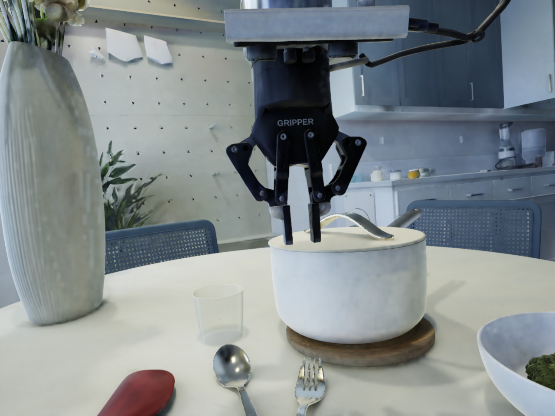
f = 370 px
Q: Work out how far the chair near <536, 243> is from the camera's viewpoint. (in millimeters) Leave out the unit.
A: 1255
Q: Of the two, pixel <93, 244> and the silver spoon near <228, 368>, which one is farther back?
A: pixel <93, 244>
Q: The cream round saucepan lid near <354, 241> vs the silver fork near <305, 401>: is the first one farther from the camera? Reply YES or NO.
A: YES
